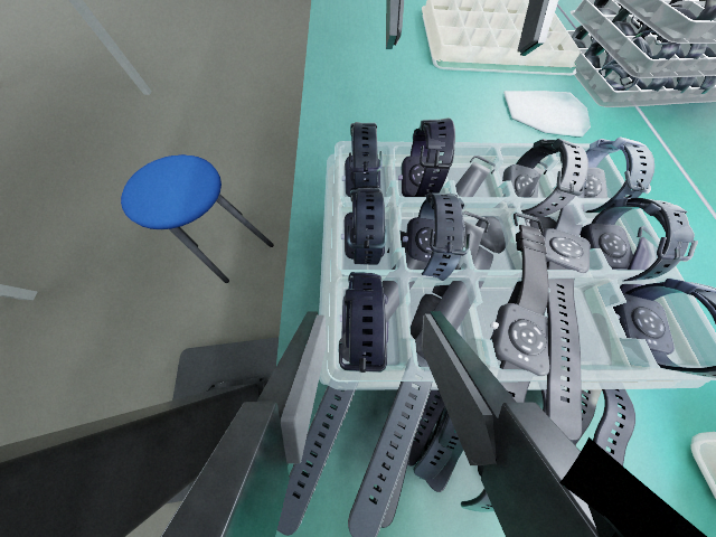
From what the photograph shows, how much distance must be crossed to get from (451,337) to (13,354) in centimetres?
169.7

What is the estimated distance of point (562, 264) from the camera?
17.7 cm

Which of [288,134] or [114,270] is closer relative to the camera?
[114,270]

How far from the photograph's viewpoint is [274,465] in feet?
0.14

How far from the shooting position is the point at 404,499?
19.3 cm

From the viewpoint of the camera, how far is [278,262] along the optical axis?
42.26 inches

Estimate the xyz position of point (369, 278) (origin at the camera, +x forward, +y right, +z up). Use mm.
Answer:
(144, 8, -6)

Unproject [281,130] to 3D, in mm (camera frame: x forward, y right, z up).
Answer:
(1420, -509, 918)

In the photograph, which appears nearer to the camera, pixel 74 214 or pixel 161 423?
pixel 161 423

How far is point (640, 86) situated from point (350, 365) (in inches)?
29.76

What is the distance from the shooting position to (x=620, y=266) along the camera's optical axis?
0.19 m

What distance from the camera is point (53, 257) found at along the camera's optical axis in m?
1.04

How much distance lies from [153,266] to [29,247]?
2.081ft

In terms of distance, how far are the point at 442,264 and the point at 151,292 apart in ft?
4.36

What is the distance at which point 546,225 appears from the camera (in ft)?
0.70

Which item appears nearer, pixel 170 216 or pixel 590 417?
pixel 590 417

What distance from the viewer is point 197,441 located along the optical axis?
484 mm

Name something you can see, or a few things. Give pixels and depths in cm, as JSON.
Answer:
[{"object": "buckled watch", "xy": [441, 138], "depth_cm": 16.9}]
